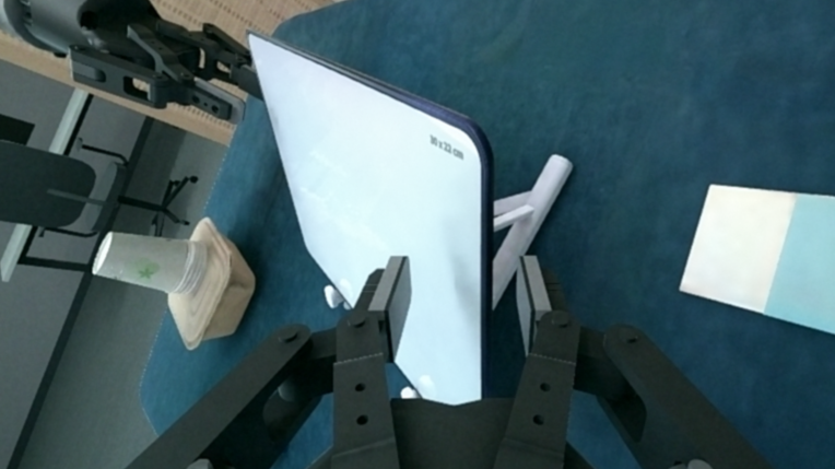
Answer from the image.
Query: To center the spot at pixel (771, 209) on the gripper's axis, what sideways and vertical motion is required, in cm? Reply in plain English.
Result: To center the spot at pixel (771, 209) on the tool axis, the gripper moves 16.2cm to the right and 0.5cm up.
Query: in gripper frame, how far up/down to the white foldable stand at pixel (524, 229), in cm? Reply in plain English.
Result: In the gripper frame, the vertical correction needed to align with the white foldable stand at pixel (524, 229) is 4.0cm down.
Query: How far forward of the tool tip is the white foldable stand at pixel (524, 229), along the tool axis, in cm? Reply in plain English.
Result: Along the tool axis, the white foldable stand sits beyond the tool tip by 12.6cm.
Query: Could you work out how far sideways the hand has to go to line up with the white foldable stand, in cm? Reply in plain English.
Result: The side-to-side move that centers the gripper on the white foldable stand is 3.9cm to the right.
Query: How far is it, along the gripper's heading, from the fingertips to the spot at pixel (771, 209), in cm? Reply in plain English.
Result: The fingertips would come level with the spot at pixel (771, 209) after a forward move of 6.1cm.
